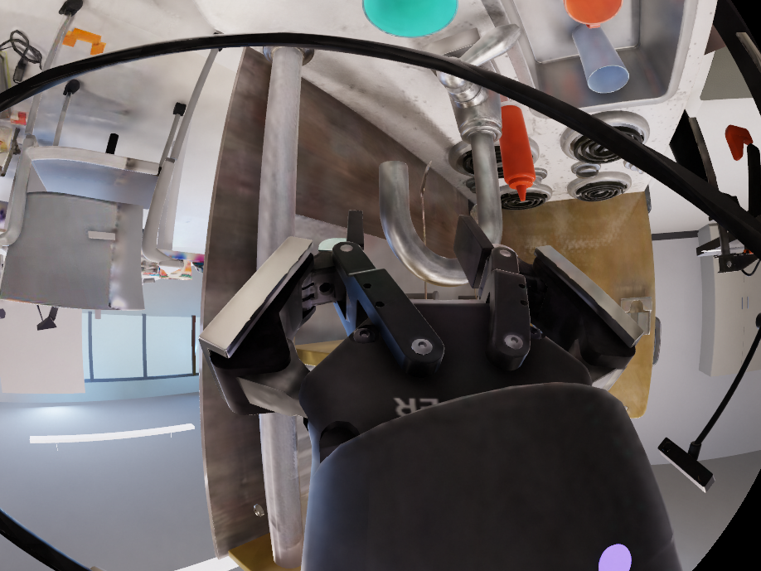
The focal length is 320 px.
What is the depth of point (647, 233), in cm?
43.3
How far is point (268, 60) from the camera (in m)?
0.24
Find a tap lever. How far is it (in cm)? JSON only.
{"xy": [501, 41], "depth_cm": 16.7}
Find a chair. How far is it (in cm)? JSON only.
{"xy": [77, 244], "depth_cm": 52.2}
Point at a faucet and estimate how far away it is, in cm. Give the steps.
Position in the image: (423, 264)
Edges: (378, 169), (441, 286)
Span in pixels = sqrt((441 - 378)**2 + (286 - 169)**2) = 133 px
Real span ~ 8.4 cm
Depth = focal length * real span / span in pixels = 320 * 8.4 / 133 = 20.2 cm
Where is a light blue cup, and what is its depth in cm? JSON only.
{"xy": [610, 67], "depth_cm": 21.1}
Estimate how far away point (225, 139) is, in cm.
21.0
